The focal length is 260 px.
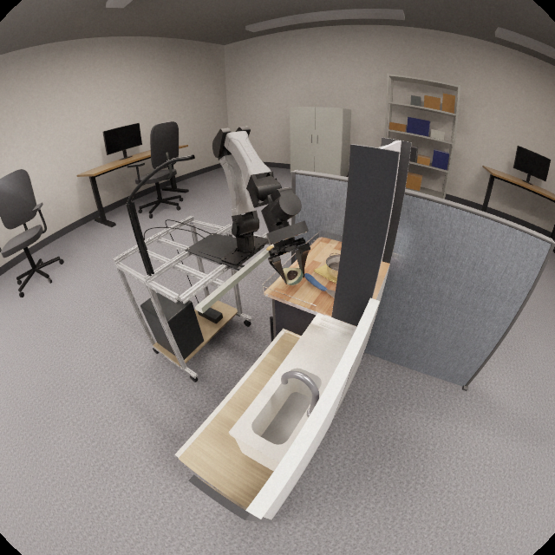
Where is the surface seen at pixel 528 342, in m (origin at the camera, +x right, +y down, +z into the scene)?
(1.705, 0.439, 1.139)

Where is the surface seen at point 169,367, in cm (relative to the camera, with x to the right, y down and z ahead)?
(-55.1, 45.8, 119.7)

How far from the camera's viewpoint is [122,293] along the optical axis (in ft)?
5.55

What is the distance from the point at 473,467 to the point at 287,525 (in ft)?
2.61

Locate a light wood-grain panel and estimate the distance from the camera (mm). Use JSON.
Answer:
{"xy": [179, 453], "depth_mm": 454}

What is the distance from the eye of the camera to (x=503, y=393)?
913mm

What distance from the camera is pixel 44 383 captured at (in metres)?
1.00

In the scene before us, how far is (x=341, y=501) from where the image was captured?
0.68m

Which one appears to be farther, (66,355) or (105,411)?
(66,355)

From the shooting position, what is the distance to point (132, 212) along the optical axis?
67.0 cm

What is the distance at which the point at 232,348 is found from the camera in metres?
1.31

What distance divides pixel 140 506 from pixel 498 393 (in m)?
1.73

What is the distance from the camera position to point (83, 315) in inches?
58.66

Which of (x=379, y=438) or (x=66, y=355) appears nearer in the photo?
(x=379, y=438)

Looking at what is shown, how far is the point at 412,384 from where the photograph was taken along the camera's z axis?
1069mm

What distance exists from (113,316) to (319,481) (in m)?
1.54

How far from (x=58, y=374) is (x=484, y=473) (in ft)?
7.31

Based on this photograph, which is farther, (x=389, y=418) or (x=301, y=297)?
(x=389, y=418)
